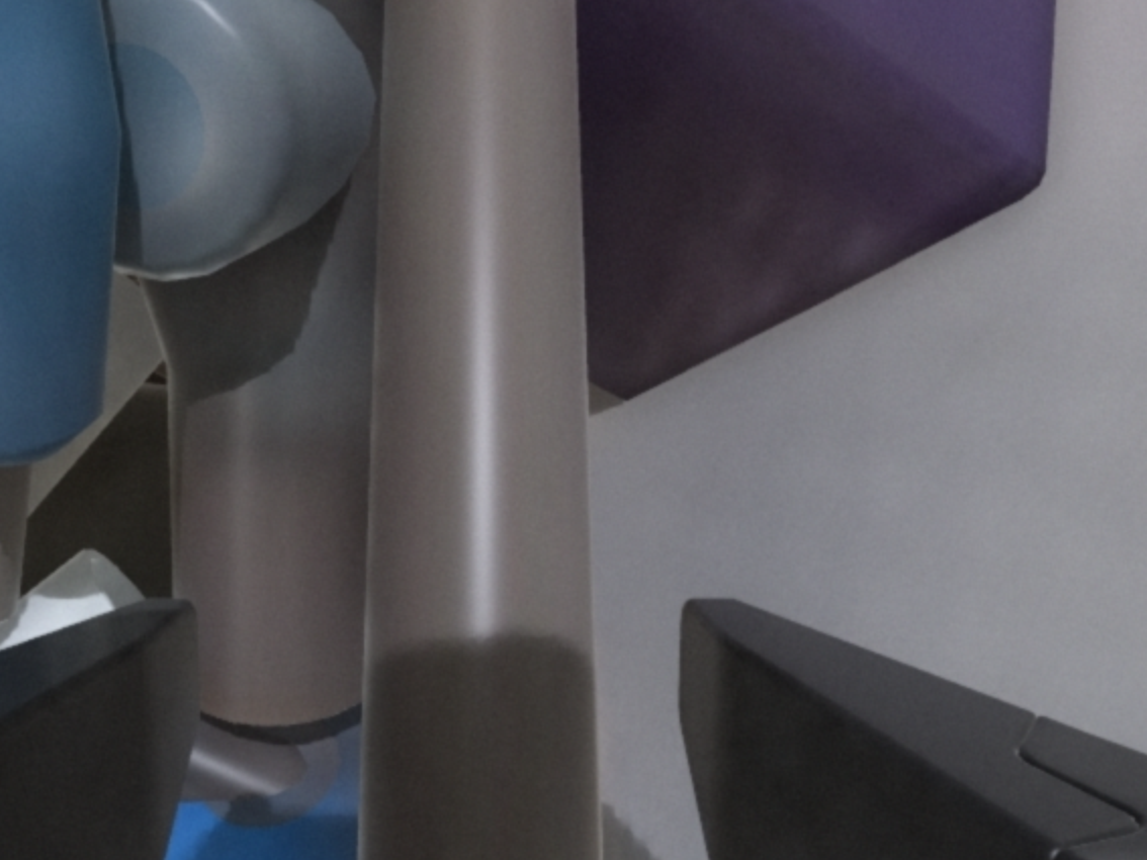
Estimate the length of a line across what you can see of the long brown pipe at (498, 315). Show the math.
Actual span ≈ 2.0 cm
Endpoints: (374, 315), (584, 315)
Span in pixels = 584 − 374 = 210 px
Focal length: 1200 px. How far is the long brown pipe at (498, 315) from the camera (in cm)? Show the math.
Distance from the camera = focal length × actual span ÷ span in pixels = 1200 × 2.0 ÷ 210 = 11.4 cm
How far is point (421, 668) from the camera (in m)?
0.097
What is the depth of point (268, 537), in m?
0.149
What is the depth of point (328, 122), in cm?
12.6
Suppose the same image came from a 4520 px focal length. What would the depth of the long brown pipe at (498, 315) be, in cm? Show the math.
Distance from the camera = focal length × actual span ÷ span in pixels = 4520 × 2.0 ÷ 210 = 43.0 cm
